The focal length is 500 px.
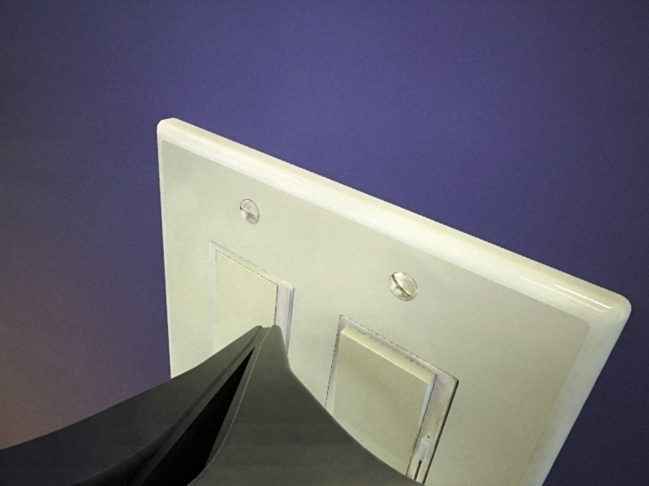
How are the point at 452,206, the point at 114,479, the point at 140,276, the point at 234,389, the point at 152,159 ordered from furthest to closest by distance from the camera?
the point at 140,276 > the point at 152,159 > the point at 452,206 > the point at 234,389 > the point at 114,479

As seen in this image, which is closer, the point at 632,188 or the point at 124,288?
the point at 632,188

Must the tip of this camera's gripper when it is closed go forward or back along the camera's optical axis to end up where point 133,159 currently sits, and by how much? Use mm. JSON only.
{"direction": "forward", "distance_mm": 50}

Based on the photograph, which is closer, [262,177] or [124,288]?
[262,177]

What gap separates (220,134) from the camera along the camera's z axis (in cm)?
13.6

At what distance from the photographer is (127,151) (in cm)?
16.8

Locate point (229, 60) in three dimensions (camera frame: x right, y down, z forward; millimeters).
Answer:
(-24, -46, 125)

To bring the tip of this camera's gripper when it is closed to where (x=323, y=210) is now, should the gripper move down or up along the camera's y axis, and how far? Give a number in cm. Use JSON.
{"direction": "up", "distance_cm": 3.0}

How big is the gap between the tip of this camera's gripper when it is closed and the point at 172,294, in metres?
0.064

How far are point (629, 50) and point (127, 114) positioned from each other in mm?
139

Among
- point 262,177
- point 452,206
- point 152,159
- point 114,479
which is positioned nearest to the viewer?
point 114,479

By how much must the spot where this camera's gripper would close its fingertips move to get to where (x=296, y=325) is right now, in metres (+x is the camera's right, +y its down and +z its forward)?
(0.006, 0.000, 0.017)

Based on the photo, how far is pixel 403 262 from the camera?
106 mm

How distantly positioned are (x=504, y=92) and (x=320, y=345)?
7.6 cm

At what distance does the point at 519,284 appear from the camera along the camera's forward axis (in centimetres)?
9.2

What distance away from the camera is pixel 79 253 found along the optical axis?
220 mm

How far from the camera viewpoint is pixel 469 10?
0.282ft

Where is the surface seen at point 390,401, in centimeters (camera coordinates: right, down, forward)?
(1.6, 3.8, 11.9)

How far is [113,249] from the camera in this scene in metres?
0.198

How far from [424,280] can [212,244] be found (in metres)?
0.067

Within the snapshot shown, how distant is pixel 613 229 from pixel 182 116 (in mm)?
112

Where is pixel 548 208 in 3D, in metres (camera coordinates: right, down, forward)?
(0.040, -0.006, 0.089)

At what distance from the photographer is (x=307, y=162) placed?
12.0cm

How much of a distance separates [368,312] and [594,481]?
0.187 ft

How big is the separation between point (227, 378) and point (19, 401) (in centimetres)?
38.6

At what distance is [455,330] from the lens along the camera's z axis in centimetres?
10.3

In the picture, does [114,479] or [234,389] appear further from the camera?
[234,389]
